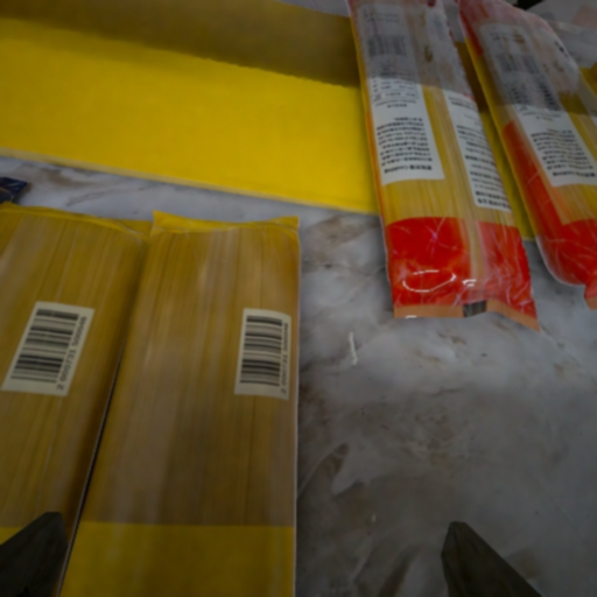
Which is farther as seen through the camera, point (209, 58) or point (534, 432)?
point (209, 58)

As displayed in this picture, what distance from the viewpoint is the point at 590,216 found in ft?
0.711

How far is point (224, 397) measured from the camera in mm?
150

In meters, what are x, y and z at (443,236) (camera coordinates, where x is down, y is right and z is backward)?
(-0.033, 0.077, -0.204)

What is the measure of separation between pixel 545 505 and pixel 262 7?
0.382 m

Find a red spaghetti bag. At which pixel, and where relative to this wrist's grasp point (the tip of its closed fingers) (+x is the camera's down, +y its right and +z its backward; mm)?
(436, 212), offset (-104, 85, -115)

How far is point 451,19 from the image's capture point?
373 millimetres

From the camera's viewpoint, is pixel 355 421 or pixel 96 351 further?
pixel 355 421

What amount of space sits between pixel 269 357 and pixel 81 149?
168mm

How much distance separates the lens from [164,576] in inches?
4.83

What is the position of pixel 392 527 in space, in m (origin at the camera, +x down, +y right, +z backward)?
(0.099, 0.040, -0.166)

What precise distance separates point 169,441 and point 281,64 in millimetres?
265

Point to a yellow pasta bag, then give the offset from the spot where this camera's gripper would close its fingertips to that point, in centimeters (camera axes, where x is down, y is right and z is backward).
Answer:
(229,311), offset (-5.2, -2.1, -7.4)

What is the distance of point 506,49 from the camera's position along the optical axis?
28.3 centimetres

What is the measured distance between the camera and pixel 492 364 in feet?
0.687

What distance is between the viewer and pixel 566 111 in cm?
25.9

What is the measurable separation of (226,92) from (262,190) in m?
0.083

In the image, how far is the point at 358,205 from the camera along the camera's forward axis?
23.8 centimetres

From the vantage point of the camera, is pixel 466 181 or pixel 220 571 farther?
pixel 466 181
